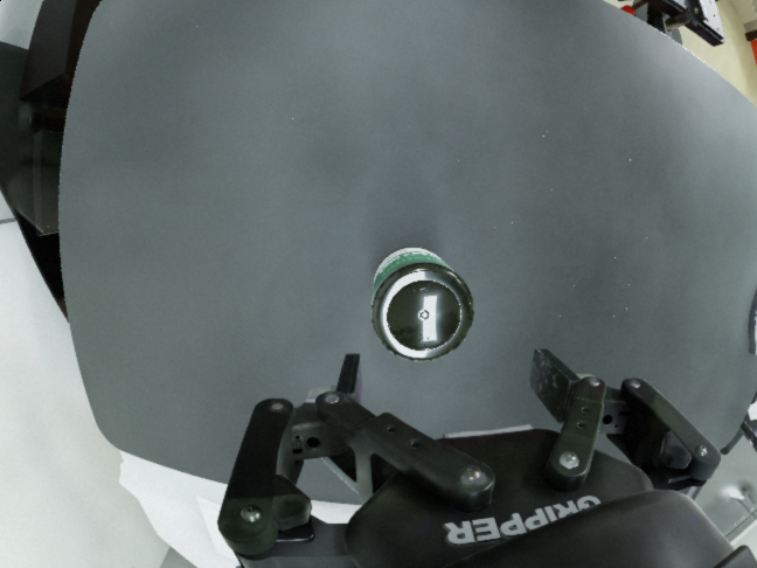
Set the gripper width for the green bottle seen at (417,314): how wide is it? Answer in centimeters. 6.1 cm
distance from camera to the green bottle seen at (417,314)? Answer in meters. 0.201 m
